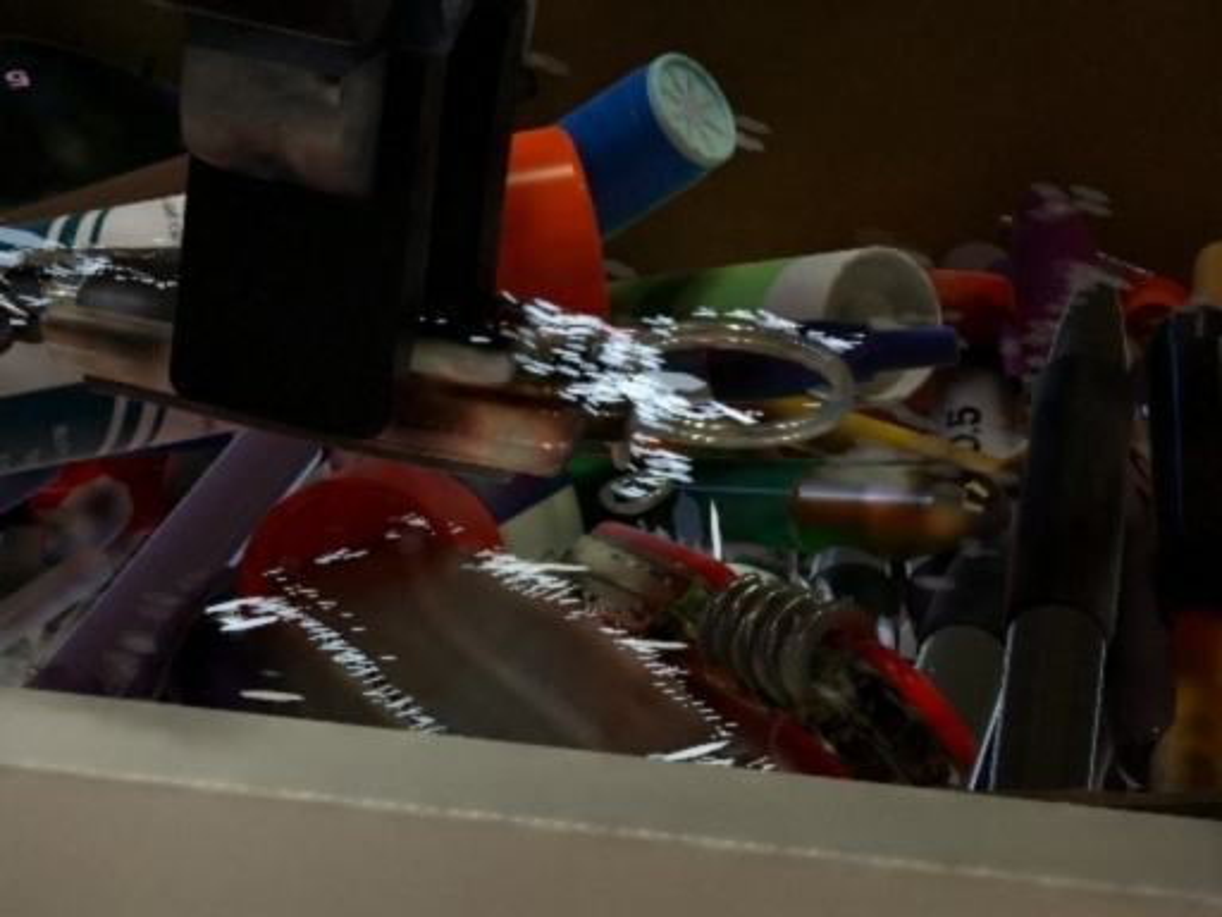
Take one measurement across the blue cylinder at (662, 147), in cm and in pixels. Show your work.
Physical size ≈ 1.6 cm
Opposite edges: (623, 79), (685, 188)
Size in pixels = sqrt((685 - 623)^2 + (188 - 79)^2) = 125 px
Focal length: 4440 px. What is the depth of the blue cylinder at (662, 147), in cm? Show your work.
Distance from the camera = focal length * physical size / size in pixels = 4440 * 1.6 / 125 = 56.8 cm
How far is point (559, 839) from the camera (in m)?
0.345
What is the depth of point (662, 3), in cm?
58.2
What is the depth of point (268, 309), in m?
0.410
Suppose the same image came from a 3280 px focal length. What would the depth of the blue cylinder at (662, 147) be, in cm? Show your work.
Distance from the camera = focal length * physical size / size in pixels = 3280 * 1.6 / 125 = 42.0 cm
